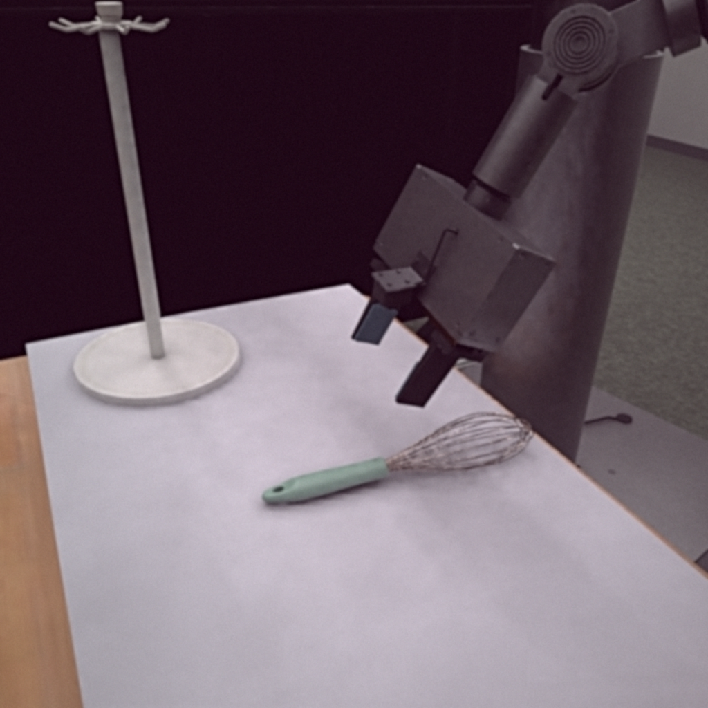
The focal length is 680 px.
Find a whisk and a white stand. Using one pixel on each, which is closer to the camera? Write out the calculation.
Whisk: pixel (359, 471), depth ≈ 67.8 cm
White stand: pixel (122, 370), depth ≈ 86.5 cm
Depths: 67.8 < 86.5
Closer to the camera: whisk
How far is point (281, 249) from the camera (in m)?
2.07
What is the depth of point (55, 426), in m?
0.78
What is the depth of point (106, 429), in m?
0.77
